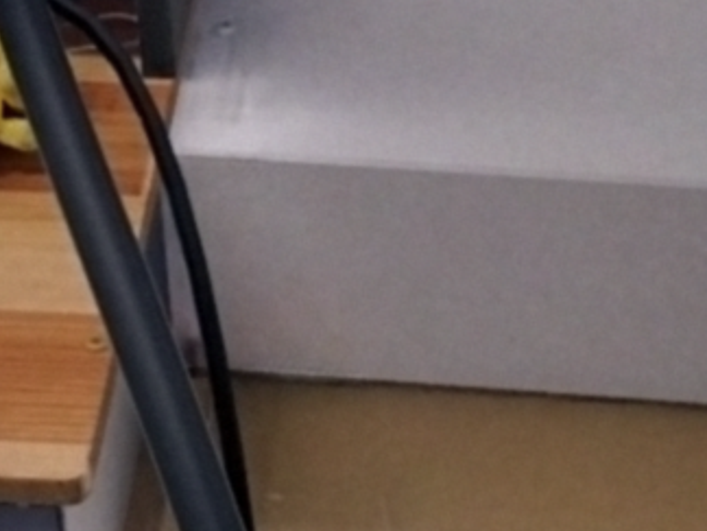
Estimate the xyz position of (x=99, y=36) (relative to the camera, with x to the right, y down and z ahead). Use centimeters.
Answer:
(-5.1, -4.6, 69.9)

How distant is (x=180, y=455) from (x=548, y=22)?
634mm

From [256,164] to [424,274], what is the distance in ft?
0.242

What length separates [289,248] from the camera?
123.8 cm

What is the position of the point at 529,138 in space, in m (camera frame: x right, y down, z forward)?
(0.061, -0.044, 1.214)

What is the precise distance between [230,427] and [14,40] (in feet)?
0.294

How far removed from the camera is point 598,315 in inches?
48.74

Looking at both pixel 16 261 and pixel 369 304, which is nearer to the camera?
pixel 16 261

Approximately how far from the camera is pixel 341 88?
4.065 ft

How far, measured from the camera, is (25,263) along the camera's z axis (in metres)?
1.146

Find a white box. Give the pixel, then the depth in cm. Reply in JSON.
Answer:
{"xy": [424, 199], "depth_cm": 121.4}

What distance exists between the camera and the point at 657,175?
119.6cm

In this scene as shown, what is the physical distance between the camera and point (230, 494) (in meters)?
0.651

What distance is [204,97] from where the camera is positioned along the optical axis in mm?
1238

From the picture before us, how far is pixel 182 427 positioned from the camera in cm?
65.4

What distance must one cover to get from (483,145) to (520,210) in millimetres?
26
